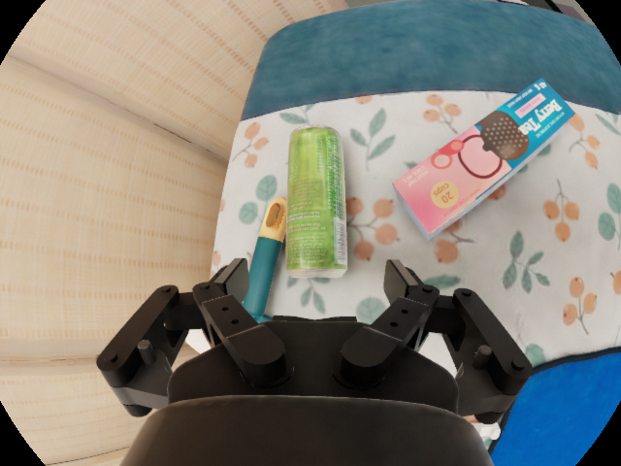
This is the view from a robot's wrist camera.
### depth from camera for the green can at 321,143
Its depth is about 0.216 metres.

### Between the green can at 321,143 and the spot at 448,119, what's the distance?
It's about 0.142 metres.

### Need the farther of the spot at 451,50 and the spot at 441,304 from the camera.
The spot at 451,50.

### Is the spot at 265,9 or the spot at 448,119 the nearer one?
The spot at 448,119 is the nearer one.

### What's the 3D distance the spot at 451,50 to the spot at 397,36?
Around 0.083 metres, point to point.

